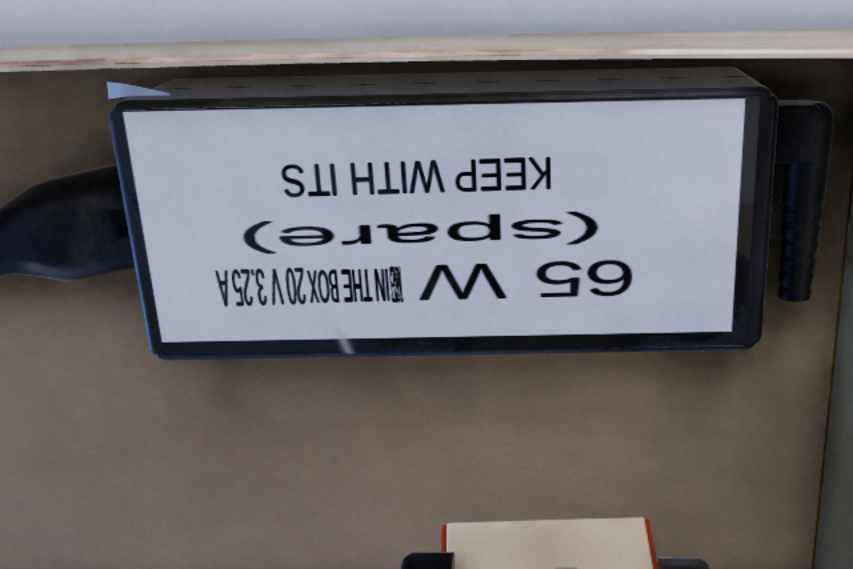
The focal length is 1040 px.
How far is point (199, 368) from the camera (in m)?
0.214
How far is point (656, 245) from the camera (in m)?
0.174
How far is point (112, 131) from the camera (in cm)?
16.7
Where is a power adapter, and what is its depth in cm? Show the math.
Pixel: (600, 197)
Edge pixels: (361, 74), (366, 357)
Span in the image = sqrt((366 - 361)**2 + (357 - 74)**2) = 283 px
Physical span ~ 4.9 cm
Depth = focal length * physical span / span in the image = 1040 * 4.9 / 283 = 18.0 cm
